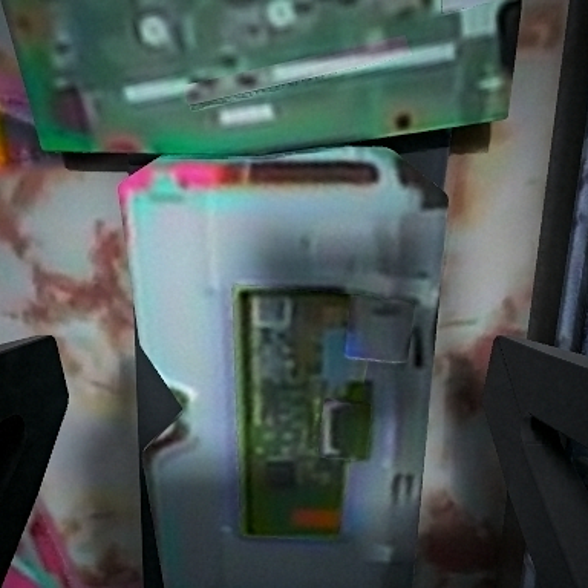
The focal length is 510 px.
| the point at <401, 541> lateral side vs the fingertips | right |
| gripper tip distance to the point at <420, 210> | 0.044 m |
| TCP correction for the point at <362, 582> | 0.021 m to the right; 0.071 m down |
| depth at the point at <362, 582> | 0.129 m |
